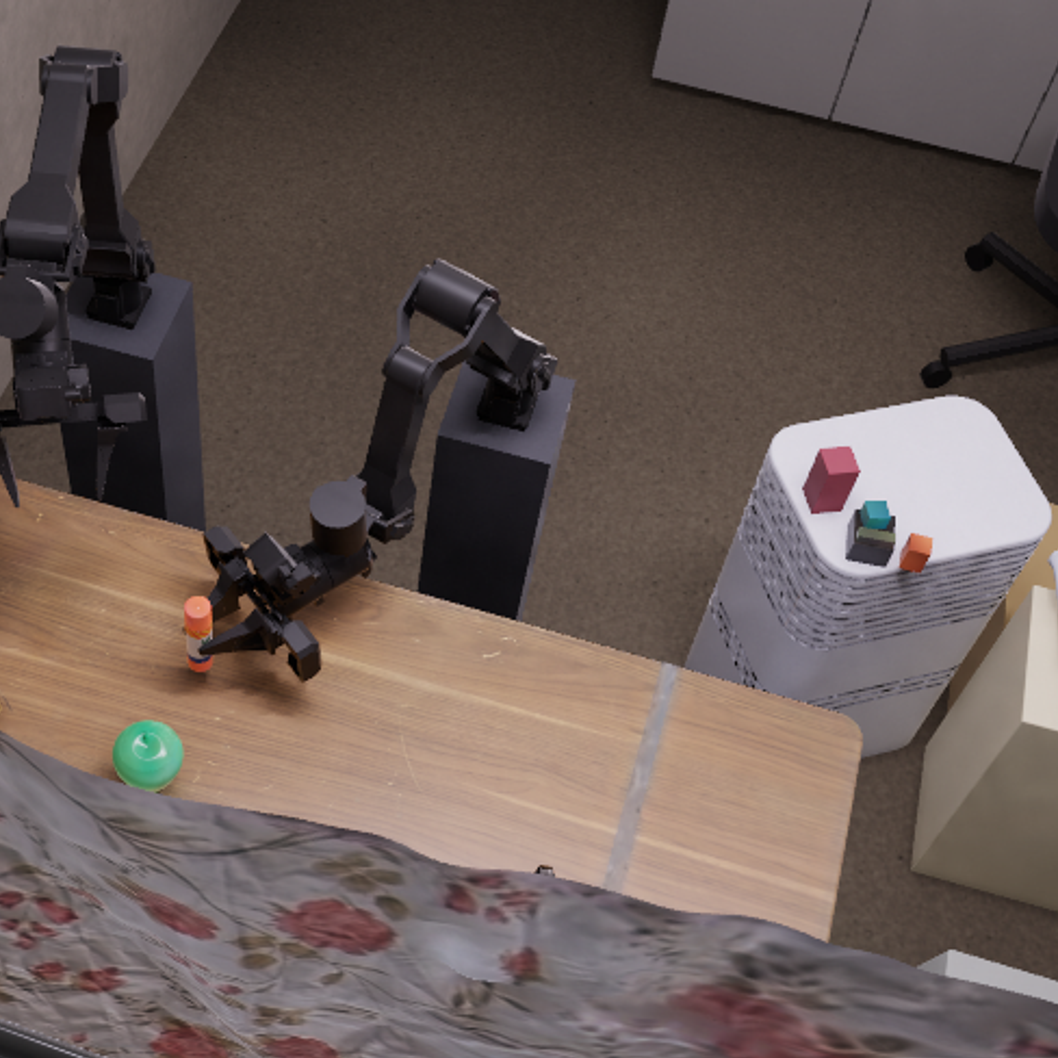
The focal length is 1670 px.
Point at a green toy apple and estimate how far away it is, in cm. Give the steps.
Location: (152, 746)
Opposite edges: (115, 745), (182, 764)
Size in the image = √((182 - 115)² + (764 - 745)²) = 70 px
Physical size ≈ 6.8 cm
Distance from the camera = focal length · physical size / size in the image = 1670 · 6.8 / 70 = 162.2 cm
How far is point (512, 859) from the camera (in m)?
1.690
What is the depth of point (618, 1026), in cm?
88.2
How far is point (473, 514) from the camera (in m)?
2.099
